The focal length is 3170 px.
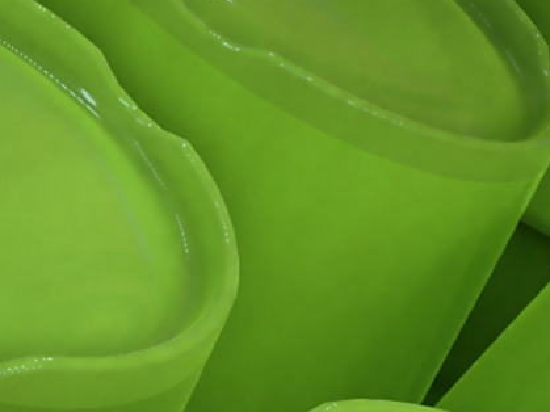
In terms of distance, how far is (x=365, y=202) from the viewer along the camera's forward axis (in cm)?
45.5

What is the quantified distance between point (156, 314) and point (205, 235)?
2.1 centimetres

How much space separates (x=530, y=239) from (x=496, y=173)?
0.087 metres

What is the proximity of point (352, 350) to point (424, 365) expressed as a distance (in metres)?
0.022

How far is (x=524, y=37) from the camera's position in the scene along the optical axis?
512mm

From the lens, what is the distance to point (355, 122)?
1.470ft

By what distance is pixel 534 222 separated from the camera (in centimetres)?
54.6

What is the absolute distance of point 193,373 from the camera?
389mm

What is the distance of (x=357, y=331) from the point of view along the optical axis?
1.533 ft

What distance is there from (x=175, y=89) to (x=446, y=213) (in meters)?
0.046

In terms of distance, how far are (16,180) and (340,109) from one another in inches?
2.69

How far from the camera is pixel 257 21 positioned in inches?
18.04

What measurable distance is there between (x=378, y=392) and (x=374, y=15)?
0.057 m

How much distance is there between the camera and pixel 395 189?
1.495ft

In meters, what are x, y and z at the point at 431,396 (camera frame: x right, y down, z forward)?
(0.028, 0.034, 0.567)

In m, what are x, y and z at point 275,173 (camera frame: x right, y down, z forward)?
(0.000, -0.005, 0.450)

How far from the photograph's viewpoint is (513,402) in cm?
44.2

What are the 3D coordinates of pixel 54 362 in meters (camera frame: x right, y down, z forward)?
(-0.025, 0.018, 0.363)
